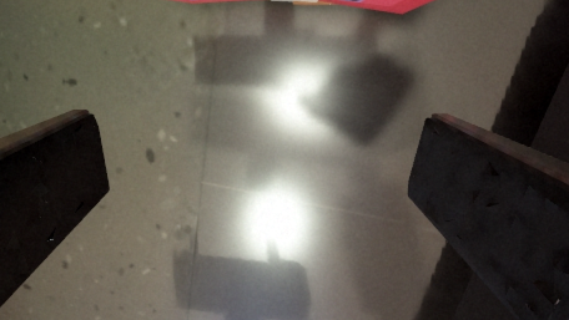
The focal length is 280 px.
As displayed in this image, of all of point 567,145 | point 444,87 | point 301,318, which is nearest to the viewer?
point 567,145

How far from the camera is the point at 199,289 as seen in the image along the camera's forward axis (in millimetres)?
400

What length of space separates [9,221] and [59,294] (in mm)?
519

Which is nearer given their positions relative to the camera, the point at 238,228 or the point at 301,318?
the point at 238,228

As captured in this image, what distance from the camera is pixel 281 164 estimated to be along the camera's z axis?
1.101 feet

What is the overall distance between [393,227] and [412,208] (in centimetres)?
3.1

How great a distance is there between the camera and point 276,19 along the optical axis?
0.930 feet

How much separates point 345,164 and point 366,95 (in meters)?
0.080

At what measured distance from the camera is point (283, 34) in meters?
0.288

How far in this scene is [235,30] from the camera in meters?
0.287

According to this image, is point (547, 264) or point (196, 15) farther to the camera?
point (196, 15)

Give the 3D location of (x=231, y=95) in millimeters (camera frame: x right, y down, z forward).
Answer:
(-62, -74, 310)

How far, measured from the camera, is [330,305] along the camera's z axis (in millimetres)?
399

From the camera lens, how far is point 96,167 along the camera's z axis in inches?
2.82

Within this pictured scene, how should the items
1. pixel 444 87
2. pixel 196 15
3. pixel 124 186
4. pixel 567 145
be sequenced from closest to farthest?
pixel 567 145, pixel 196 15, pixel 444 87, pixel 124 186

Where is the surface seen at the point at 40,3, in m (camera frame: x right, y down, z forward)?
(-0.278, -0.179, 0.279)

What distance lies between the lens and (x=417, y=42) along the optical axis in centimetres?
29.0

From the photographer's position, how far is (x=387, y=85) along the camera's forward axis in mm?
304

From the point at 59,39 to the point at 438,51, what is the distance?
41.3 centimetres

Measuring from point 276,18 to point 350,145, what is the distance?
0.158 m

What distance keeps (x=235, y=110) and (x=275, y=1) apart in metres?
0.120

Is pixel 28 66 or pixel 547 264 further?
pixel 28 66

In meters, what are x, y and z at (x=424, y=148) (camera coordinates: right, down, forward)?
(0.036, -0.003, 0.079)
